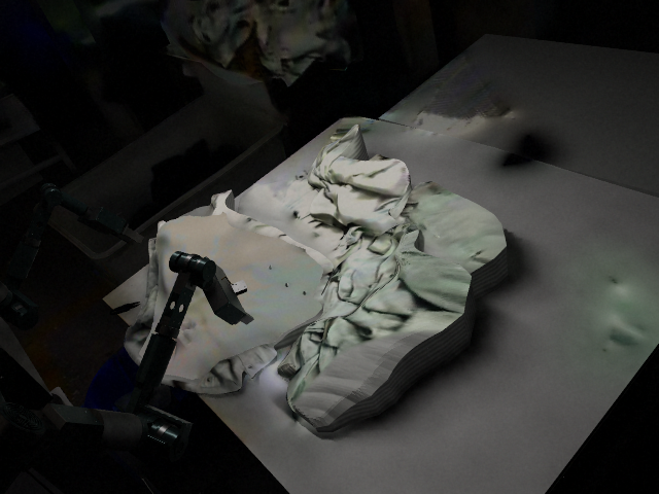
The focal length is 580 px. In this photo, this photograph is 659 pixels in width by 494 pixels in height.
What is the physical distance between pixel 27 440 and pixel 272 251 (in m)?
1.041

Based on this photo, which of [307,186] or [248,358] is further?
[307,186]

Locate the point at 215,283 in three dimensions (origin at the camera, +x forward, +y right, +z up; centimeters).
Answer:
(132.7, -26.2, -8.4)

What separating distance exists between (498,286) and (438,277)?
23.0 cm

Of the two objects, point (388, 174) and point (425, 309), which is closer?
point (425, 309)

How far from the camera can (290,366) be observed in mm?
1514

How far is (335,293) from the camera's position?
5.397ft

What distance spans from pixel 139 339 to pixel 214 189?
56.11 inches

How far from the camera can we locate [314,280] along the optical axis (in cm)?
170.3

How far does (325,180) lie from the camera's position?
2.023m

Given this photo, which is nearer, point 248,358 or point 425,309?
point 425,309

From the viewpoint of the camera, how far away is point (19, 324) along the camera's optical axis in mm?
1572

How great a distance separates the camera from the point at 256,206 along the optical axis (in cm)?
215.6

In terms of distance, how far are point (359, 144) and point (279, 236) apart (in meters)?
0.538

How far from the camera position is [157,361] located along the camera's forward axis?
1.146 meters

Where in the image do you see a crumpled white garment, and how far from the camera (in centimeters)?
(326, 207), 190.0 centimeters

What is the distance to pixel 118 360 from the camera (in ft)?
8.588

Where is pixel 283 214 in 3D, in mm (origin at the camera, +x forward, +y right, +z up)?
(2047, -163, 115)
